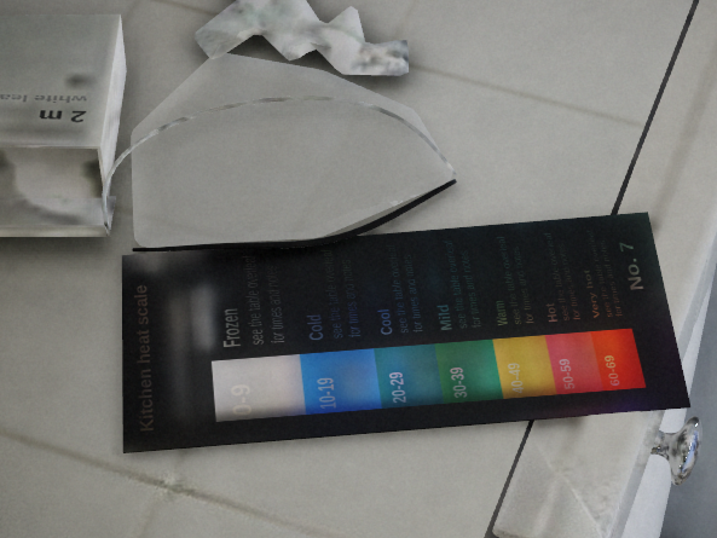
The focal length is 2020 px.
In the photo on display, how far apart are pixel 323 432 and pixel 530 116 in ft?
0.593

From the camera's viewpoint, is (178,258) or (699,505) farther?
(699,505)

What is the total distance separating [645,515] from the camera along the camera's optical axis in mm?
1081

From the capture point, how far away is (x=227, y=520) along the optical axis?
716 mm

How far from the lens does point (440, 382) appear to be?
75.1 centimetres

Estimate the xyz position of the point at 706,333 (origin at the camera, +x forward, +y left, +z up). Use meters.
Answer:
(1.131, -0.195, -0.036)

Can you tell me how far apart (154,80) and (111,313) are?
125 millimetres

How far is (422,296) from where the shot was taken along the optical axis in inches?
30.60

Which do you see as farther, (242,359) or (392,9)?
(392,9)

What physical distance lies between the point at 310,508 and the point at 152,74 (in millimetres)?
228

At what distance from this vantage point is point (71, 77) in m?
0.807

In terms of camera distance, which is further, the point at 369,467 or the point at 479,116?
the point at 479,116

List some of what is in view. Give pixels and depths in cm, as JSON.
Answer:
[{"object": "flat translucent sheet", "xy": [255, 177], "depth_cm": 80.6}, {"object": "black leaflet", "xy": [244, 356], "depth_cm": 76.0}, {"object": "mottled whitish scrap", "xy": [287, 17], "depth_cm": 86.1}]

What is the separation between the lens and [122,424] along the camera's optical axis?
2.435 ft

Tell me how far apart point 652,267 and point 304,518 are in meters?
0.175

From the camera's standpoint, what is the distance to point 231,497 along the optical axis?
0.722 m

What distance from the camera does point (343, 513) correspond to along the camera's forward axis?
71.8cm

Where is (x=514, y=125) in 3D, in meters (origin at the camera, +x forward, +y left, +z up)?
(0.837, -0.065, 0.060)
